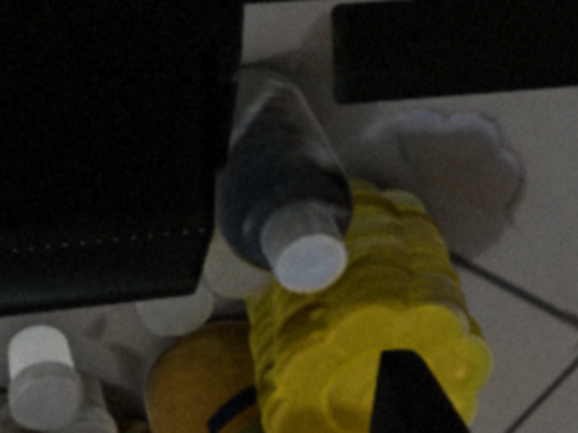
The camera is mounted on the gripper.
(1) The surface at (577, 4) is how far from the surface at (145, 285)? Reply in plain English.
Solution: About 0.051 m, straight-line.
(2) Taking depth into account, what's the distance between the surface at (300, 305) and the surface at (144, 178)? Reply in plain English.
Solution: About 0.361 m, straight-line.
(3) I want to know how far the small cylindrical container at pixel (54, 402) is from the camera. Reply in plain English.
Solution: The depth is 0.553 m.
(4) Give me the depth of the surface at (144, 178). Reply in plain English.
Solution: That's 0.135 m.
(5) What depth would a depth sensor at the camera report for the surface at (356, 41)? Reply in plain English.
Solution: About 0.136 m.
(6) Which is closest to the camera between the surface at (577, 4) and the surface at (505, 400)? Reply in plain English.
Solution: The surface at (577, 4), it seems.
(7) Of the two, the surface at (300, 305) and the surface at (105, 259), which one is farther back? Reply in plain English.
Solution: The surface at (300, 305) sits farther back.
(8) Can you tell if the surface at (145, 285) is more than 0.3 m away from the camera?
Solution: no
